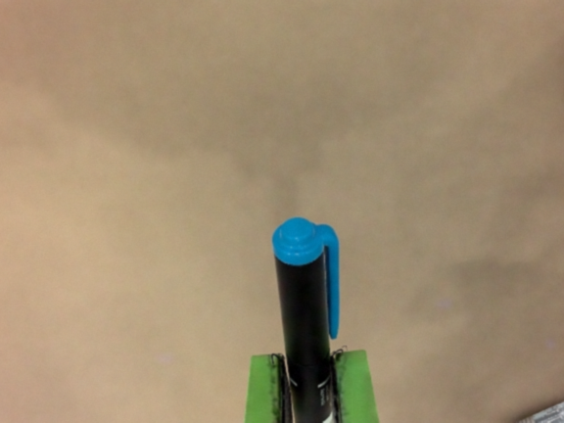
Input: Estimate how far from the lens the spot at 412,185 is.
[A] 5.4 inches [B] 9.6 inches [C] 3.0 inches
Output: B
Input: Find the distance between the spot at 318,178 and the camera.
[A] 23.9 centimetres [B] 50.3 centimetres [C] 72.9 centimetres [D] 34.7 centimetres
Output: A
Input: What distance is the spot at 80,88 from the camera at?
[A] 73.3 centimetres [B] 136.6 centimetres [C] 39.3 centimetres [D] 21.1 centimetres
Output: D
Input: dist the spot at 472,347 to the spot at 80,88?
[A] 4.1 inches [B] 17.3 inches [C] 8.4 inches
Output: C
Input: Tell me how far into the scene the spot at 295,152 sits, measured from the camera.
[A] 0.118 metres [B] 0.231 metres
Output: B
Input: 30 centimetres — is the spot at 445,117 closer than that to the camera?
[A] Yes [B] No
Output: A
